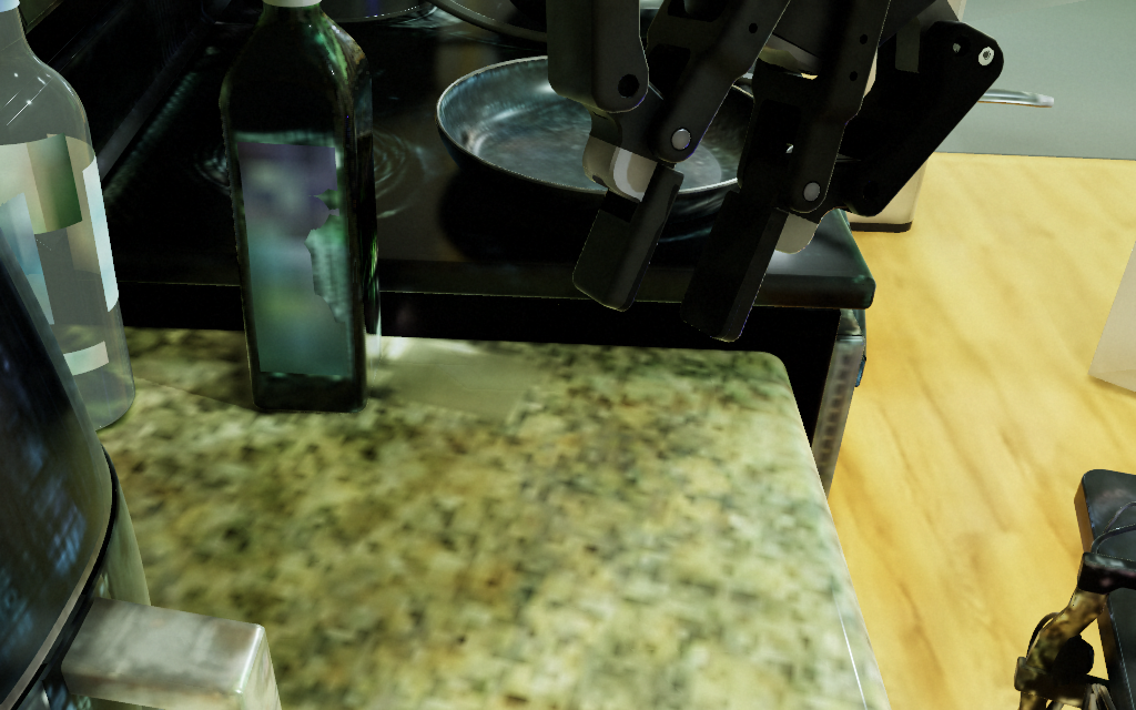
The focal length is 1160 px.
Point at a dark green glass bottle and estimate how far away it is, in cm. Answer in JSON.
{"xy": [304, 229], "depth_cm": 66.6}
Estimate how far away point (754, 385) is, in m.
0.796
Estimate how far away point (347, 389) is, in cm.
72.9
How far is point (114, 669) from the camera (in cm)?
35.5
